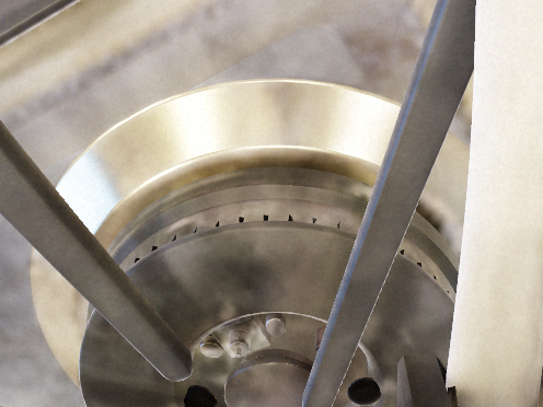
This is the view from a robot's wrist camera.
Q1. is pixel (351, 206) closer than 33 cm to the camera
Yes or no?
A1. yes

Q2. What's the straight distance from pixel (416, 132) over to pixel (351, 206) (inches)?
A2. ~3 in

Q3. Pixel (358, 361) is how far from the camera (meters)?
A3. ~0.28 m

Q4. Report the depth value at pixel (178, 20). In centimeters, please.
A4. ~25 cm

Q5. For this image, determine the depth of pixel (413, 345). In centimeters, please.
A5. ~26 cm

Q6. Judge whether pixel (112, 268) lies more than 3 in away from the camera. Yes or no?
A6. yes

